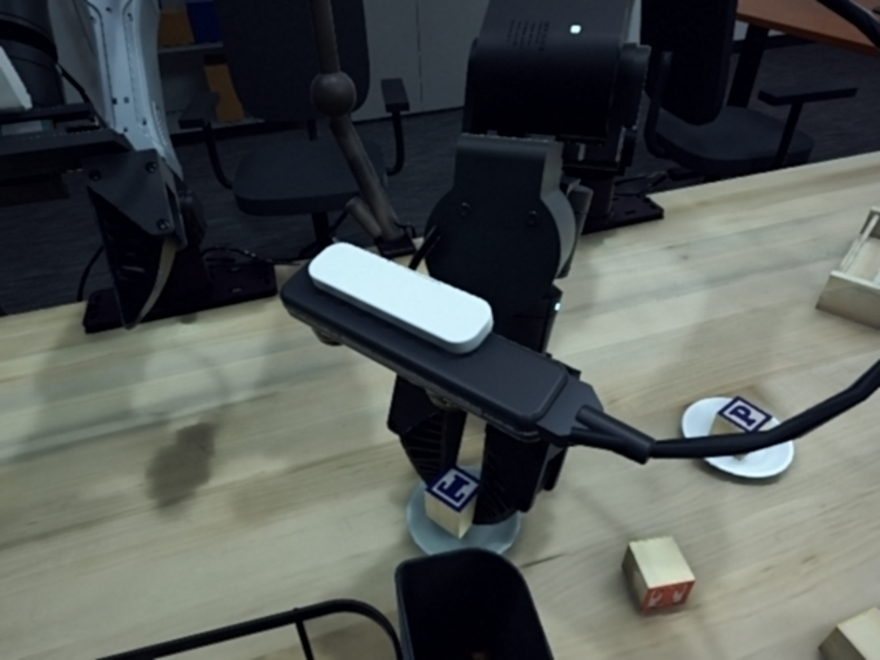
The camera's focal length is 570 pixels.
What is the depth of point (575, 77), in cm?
26.5
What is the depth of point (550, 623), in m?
0.351
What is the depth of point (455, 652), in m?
0.281
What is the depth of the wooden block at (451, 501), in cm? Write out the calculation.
Real size ≈ 4.1 cm
Edges: (436, 523), (471, 474)
Apparent size = √((471 − 436)² + (523 − 474)²) = 60 px
Depth = focal length × real size / apparent size = 570 × 4.1 / 60 = 39.0 cm
